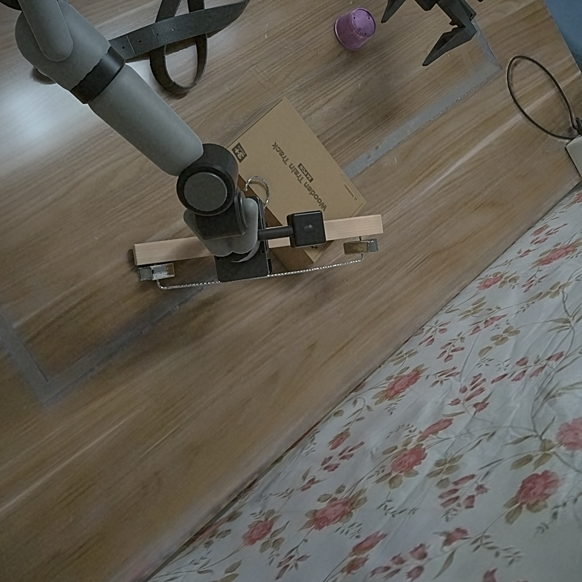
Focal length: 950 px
**How far is the white power box near (572,147) from me, looking through this camera?**
1.79 m

**Camera-to-purple round container near (357,21) range?**
1.51 m

**How far away does the wooden bar near (176,246) sit from the point where this was shot?**
1.26 m

**Work out how much farther the spot at pixel (542,230) lies from the camera than the spot at pixel (432,517) does.**
0.69 m

**Work out how far the black belt near (185,29) is from the camera's viewpoint.**
1.33 m

**Is the spot at pixel (270,408) in excess of 2 m from the lens? Answer yes or no.**
no

**Is the spot at pixel (56,97) less than 3.1 m from the camera? Answer yes or no.**
yes

**What depth does the camera see the spot at pixel (496,383) at?**
1.18 m

